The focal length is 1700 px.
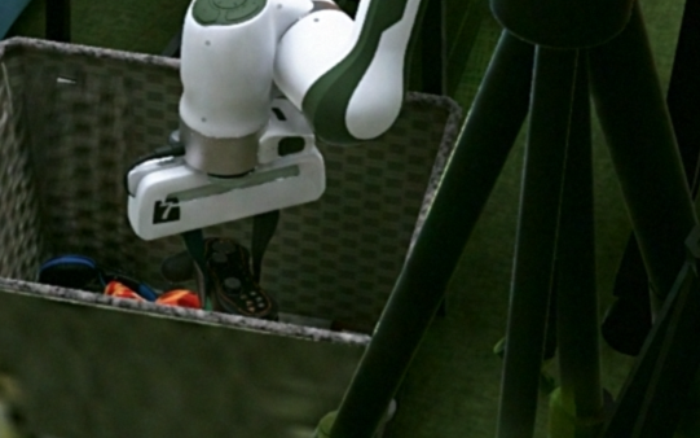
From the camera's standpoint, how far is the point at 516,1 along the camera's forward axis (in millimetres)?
932

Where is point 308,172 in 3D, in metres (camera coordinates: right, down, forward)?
(-0.042, -0.046, 1.721)

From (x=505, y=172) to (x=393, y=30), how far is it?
757 millimetres

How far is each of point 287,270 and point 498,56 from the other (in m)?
1.037

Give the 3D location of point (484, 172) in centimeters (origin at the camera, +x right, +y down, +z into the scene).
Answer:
(8.3, -2.8, 105.6)

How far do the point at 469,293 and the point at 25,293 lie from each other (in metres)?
0.685

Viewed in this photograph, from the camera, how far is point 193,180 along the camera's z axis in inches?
65.64

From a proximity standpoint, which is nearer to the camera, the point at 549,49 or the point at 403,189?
the point at 549,49

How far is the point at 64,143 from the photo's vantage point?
1.962 meters

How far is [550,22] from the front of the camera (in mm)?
928

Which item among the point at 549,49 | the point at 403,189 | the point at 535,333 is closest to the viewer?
the point at 549,49

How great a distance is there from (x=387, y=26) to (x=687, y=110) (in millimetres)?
557

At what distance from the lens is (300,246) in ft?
6.517

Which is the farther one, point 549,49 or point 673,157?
point 673,157

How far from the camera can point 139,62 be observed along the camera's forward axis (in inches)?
73.81

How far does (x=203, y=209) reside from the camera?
1696 millimetres

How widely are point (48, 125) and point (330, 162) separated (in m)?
0.330

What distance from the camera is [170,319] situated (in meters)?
1.564

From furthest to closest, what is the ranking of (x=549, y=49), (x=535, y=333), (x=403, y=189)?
(x=403, y=189) → (x=535, y=333) → (x=549, y=49)

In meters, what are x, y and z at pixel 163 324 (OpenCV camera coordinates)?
(-0.172, 0.098, 1.573)

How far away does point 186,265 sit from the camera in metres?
1.801

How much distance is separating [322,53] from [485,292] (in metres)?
0.605
